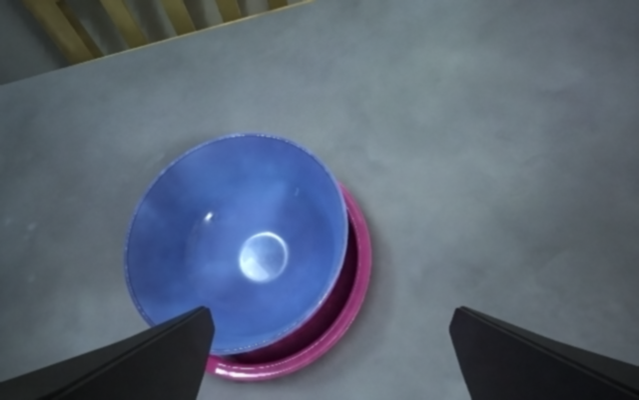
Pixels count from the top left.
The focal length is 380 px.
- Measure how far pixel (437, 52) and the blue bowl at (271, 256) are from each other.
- 255 mm
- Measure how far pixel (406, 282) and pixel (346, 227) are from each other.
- 87 mm
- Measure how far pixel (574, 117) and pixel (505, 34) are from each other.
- 108 mm
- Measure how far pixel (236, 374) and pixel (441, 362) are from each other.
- 142 mm
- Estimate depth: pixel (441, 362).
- 262 mm
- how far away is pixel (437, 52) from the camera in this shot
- 372 mm
